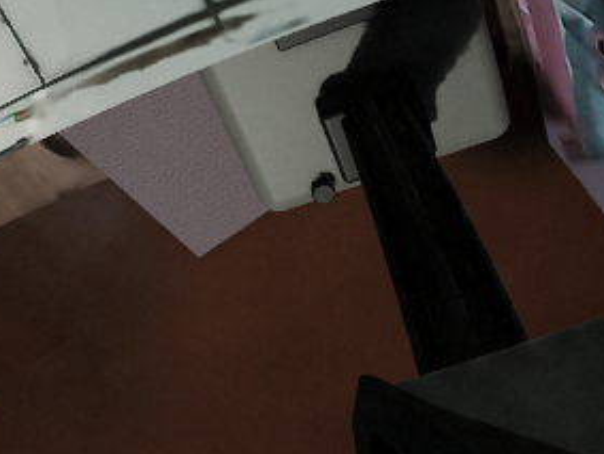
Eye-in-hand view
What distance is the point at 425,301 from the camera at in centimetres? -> About 64.1 centimetres
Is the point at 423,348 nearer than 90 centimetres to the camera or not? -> Yes
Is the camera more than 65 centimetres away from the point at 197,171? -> Yes
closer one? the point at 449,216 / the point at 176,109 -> The point at 449,216
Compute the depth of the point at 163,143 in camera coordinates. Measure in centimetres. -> About 131.3 centimetres
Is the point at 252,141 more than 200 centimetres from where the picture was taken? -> No
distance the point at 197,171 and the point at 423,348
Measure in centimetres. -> About 86.6 centimetres
